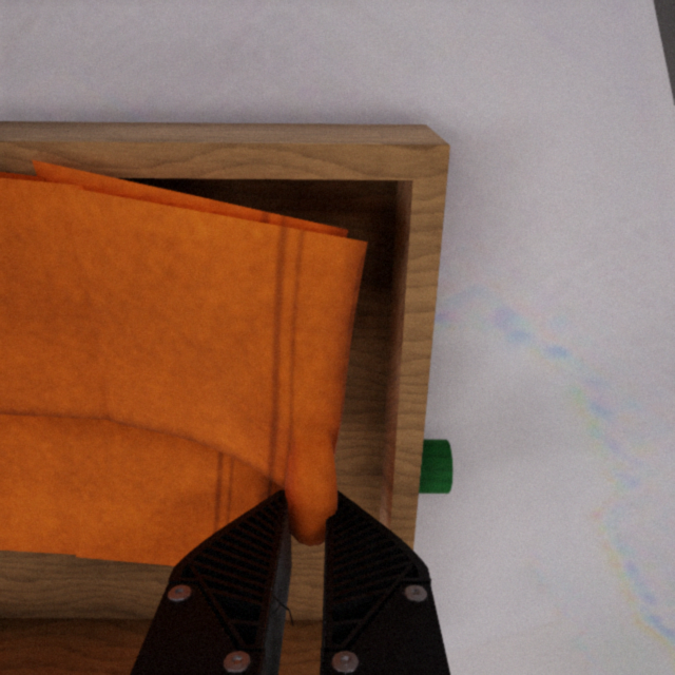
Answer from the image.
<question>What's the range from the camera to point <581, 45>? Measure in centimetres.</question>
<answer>approximately 15.6 centimetres</answer>
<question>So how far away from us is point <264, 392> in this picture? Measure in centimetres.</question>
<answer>approximately 15.5 centimetres</answer>
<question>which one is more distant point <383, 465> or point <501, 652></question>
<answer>point <501, 652></answer>
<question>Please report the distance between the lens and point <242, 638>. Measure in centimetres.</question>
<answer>approximately 11.3 centimetres</answer>
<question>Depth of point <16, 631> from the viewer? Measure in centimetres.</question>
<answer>approximately 24.8 centimetres</answer>
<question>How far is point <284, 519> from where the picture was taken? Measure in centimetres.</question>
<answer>approximately 15.5 centimetres</answer>
